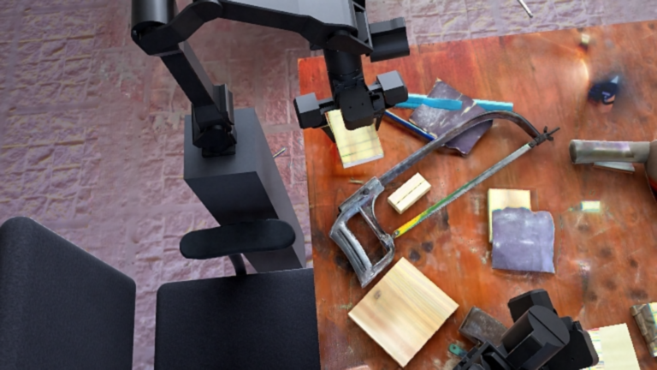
closer to viewer the worn purple sandpaper at (449,119) vs the square pale wood board at (409,303): square pale wood board
the spot at pixel (384,326) or the blue ruler at (416,98) in front: spot at pixel (384,326)
the spot at pixel (384,326)–the blue ruler at (416,98) distance (inches): 17.4
